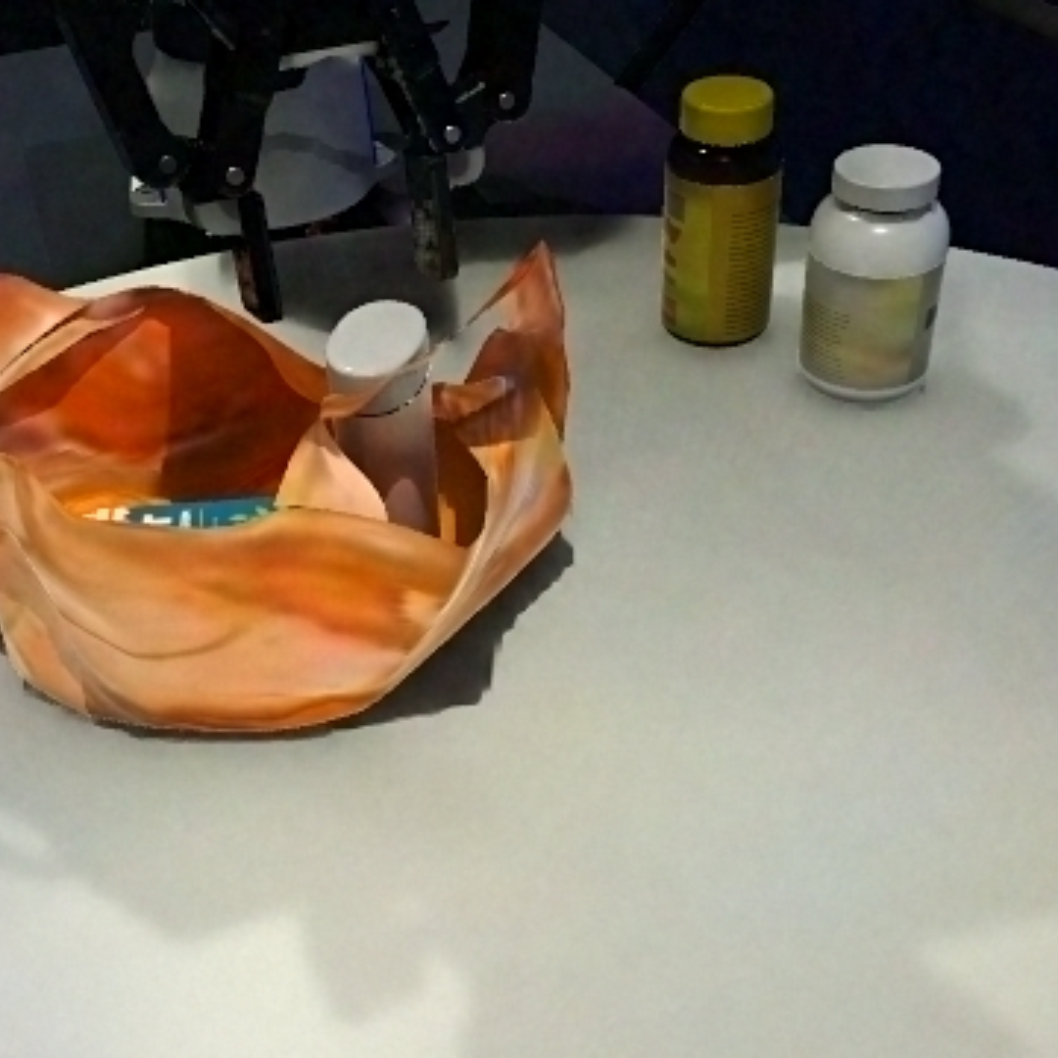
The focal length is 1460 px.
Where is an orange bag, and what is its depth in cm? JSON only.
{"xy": [207, 386], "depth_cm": 60.1}
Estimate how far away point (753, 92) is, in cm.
61.2
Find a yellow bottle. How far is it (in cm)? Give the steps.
Position in the image: (739, 233)
Edge pixels: (716, 349), (724, 144)
Size in pixels = √((724 − 716)² + (349 − 144)²) = 205 px
Real size ≈ 9.3 cm
Distance = focal length × real size / size in pixels = 1460 × 9.3 / 205 = 66.2 cm
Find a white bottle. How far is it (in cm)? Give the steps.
Position in the image: (856, 351)
Edge pixels: (863, 402), (881, 211)
Size in pixels = √((881 − 863)² + (402 − 211)²) = 192 px
Real size ≈ 8.2 cm
Distance = focal length × real size / size in pixels = 1460 × 8.2 / 192 = 62.4 cm
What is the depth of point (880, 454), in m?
0.595
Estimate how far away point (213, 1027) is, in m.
0.400
